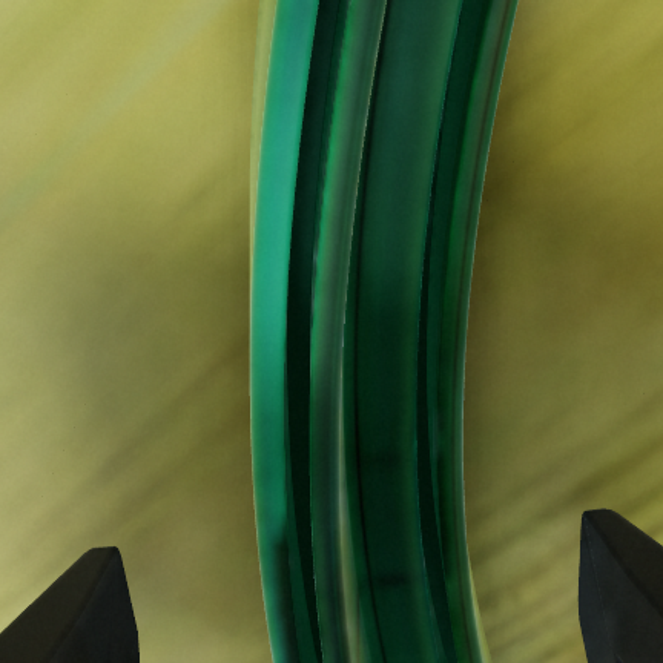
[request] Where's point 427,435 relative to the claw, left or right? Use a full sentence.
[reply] From the hand's current position, point 427,435 is to the right.
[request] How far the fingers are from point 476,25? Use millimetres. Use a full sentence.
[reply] Point 476,25 sits 57 mm from the gripper's fingertips.
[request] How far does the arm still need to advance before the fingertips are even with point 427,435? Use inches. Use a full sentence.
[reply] The along-axis distance from the fingertips to point 427,435 works out to 1.4 in.
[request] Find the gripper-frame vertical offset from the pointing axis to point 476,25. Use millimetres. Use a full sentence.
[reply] The gripper's vertical error to point 476,25, expressed in its own frame, is 49 mm up.
